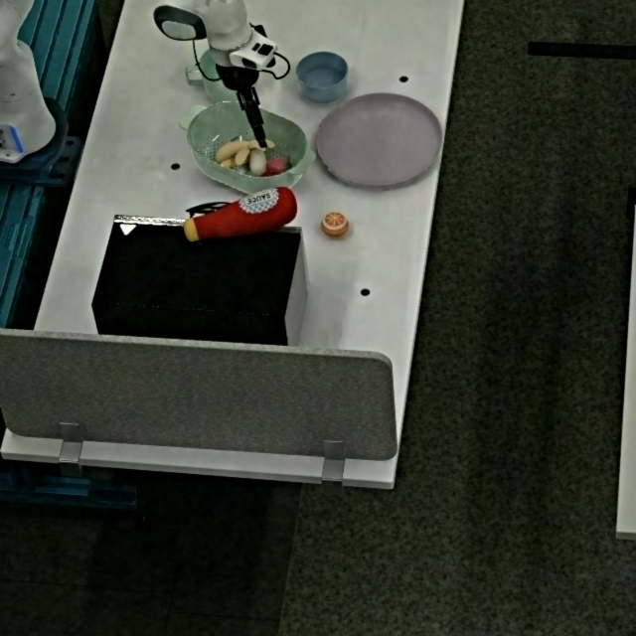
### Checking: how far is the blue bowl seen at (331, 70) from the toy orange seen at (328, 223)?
0.47 m

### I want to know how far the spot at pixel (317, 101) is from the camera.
4.99 m

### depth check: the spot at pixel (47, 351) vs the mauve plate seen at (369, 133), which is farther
the mauve plate seen at (369, 133)

